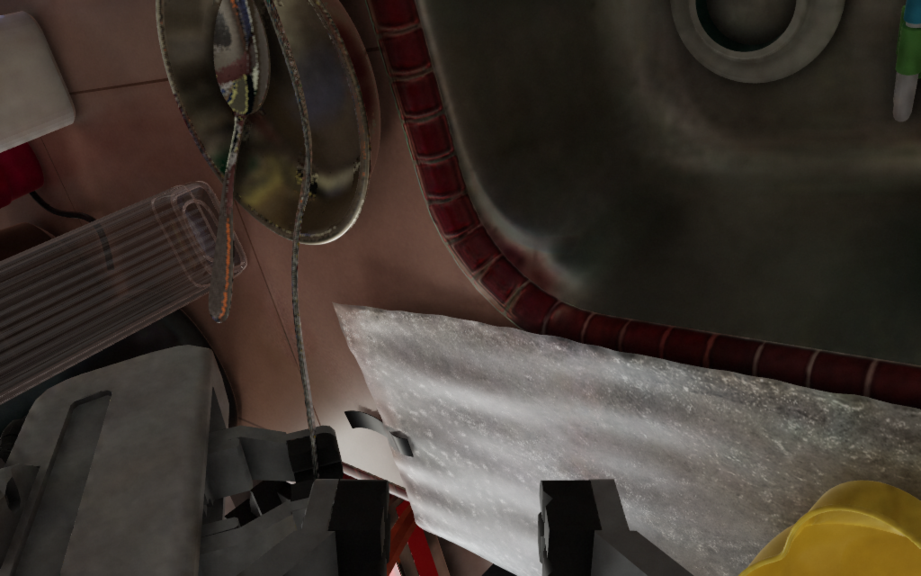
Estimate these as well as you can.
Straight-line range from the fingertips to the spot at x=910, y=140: 32.0 centimeters.
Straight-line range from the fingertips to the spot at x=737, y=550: 23.4 centimeters.
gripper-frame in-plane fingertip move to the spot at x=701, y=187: 13.0 centimeters right; 2.1 centimeters down.
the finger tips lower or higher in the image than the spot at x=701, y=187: Lower.
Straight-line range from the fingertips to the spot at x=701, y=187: 31.8 centimeters.
